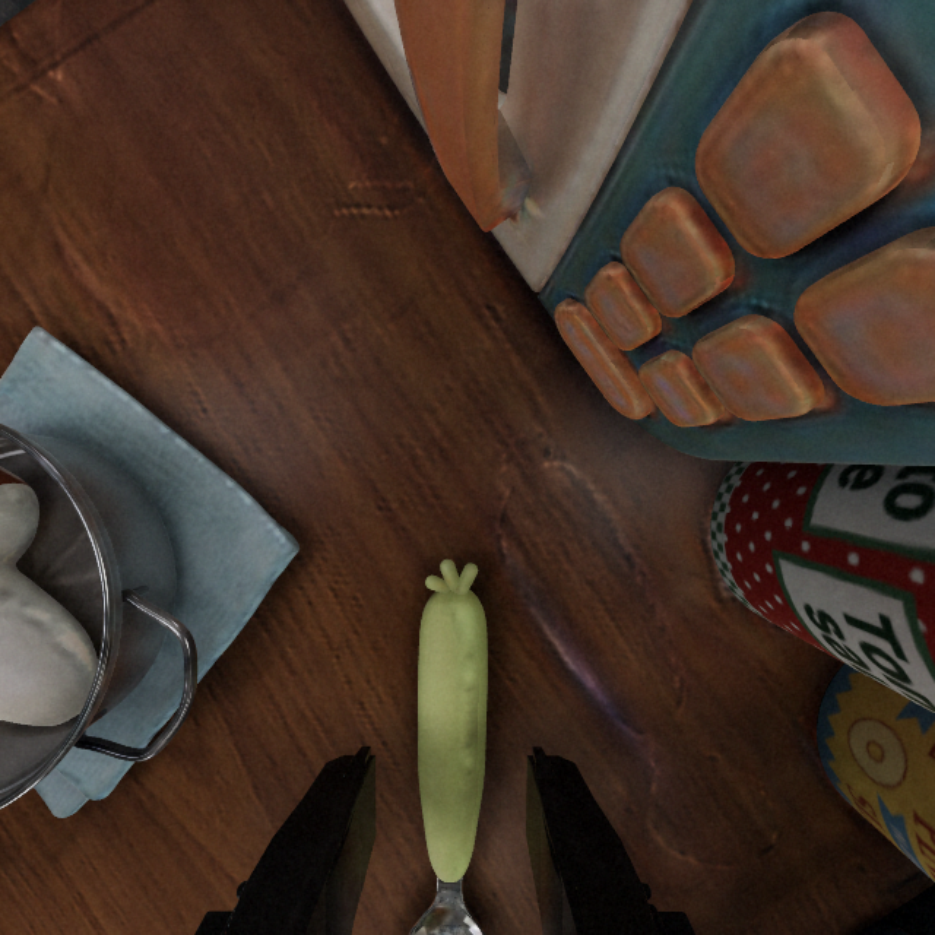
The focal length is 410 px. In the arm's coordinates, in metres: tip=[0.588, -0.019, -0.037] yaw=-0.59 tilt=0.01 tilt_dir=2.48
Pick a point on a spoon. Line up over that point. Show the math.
Spoon: pixel (441, 668)
Spot straight below the gripper: (452, 776)
Gap right in the image ~ -0.003 m
Gap up in the image ~ 0.032 m
Image right, in the arm's axes = (cos(yaw), sin(yaw)) = (cos(-0.59), sin(-0.59)) = (0.831, -0.556)
Image up, in the arm's axes = (-sin(yaw), cos(yaw)) = (0.556, 0.831)
Move = gap right * image right + gap up * image up = -0.003 * (0.831, -0.556) + 0.032 * (0.556, 0.831) = (0.015, 0.028) m
New position = tip + move = (0.588, -0.019) + (0.015, 0.028) = (0.603, 0.009) m
Length of the move = sqrt(0.015**2 + 0.028**2) = 0.032 m
Lined up before the move (within 0.02 m)? 0.032 >= 0.02, so no
